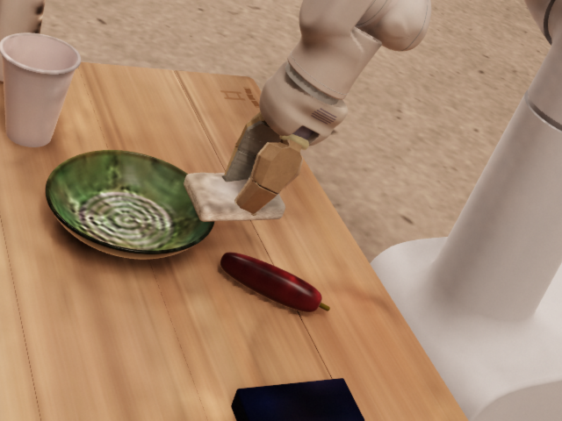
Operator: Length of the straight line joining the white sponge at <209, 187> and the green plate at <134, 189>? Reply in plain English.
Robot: It's about 149 millimetres.
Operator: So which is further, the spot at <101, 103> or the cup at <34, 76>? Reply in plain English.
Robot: The spot at <101, 103> is farther.
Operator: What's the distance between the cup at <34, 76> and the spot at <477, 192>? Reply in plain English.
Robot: approx 657 millimetres
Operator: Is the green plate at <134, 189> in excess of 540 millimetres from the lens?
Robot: yes
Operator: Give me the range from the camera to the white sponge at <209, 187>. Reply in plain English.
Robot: Looks like 994 millimetres.
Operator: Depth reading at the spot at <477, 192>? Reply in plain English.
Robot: Maybe 1292 millimetres.
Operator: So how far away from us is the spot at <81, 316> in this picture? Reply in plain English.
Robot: Somewhere near 917 millimetres.
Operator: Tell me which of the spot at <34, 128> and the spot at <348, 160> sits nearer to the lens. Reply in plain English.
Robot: The spot at <34, 128> is nearer.
